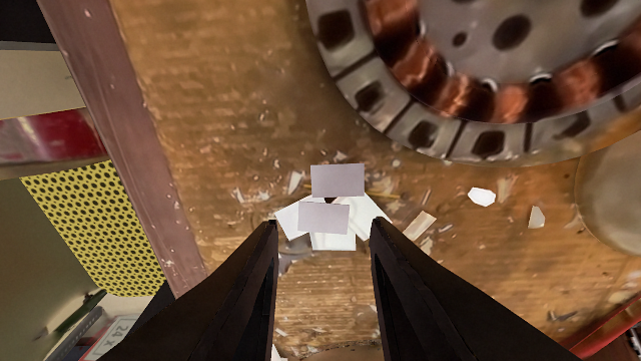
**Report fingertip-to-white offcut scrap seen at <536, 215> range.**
11 centimetres

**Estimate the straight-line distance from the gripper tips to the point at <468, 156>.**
6 centimetres

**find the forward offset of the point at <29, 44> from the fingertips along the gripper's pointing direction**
24 centimetres

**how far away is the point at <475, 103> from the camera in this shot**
8 centimetres

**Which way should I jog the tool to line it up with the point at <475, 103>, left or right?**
right

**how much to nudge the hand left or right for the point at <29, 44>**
31 centimetres to the left

